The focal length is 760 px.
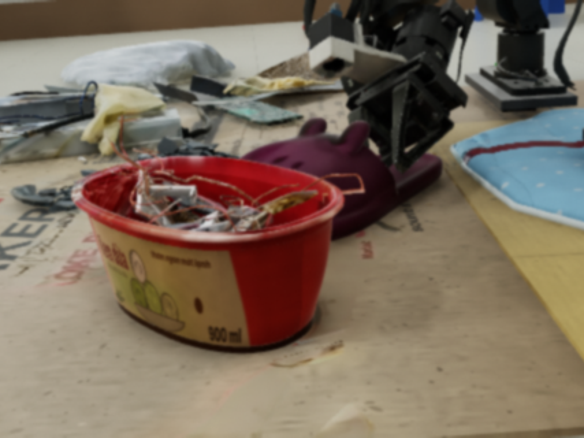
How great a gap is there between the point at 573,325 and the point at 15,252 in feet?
1.444

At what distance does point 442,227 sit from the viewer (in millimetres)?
630

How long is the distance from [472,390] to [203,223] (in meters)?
0.205

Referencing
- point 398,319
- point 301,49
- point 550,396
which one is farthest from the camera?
point 301,49

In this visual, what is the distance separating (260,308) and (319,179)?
9.8cm

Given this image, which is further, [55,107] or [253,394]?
[55,107]

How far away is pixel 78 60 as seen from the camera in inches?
61.69

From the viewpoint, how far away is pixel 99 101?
935 millimetres

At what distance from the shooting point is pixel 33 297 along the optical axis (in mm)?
548

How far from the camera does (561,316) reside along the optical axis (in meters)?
0.461

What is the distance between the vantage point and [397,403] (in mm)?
393

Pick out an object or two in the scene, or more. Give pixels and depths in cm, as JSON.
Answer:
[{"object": "yellow glove", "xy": [107, 95], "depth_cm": 94.4}, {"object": "green circuit board", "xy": [249, 114], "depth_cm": 106.9}]

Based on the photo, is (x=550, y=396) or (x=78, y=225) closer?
(x=550, y=396)

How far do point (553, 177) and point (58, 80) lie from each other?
122.4 centimetres

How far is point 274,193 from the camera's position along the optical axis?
0.533 metres

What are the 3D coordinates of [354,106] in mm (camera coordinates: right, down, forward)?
(61, -109, 737)

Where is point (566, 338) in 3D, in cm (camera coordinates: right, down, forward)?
(16.1, 7.0, 44.4)

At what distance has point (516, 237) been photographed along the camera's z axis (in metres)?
0.588
